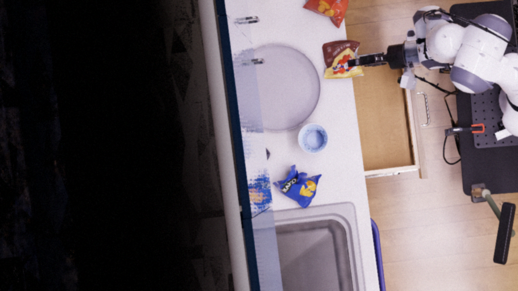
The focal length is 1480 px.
Question: Depth of the blue plastic cup located at (317, 137) from the viewer?
A: 8.8 ft B: 14.8 ft
Answer: B: 14.8 ft

Question: Please determine how far apart the blue plastic cup located at (317, 137) and the blue chip bag located at (296, 186) are.
A: 0.6 ft B: 0.9 ft
Answer: A: 0.6 ft

Question: Does the blue plastic cup located at (317, 137) fit in 0.5 ft of space side to side?
A: Yes B: No
Answer: A: Yes

